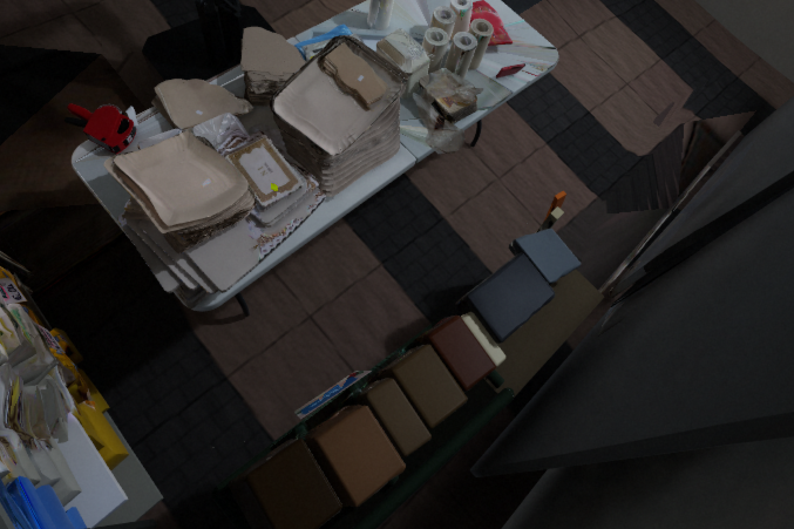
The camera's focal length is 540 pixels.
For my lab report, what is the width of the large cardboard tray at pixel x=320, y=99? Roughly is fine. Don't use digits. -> thirty-five centimetres
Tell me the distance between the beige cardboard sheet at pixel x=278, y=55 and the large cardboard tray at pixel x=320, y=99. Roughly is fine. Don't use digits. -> forty-one centimetres
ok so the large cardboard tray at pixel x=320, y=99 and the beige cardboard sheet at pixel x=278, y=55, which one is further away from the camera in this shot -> the beige cardboard sheet
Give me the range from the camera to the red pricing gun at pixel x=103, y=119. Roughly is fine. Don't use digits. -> one hundred seventy-nine centimetres
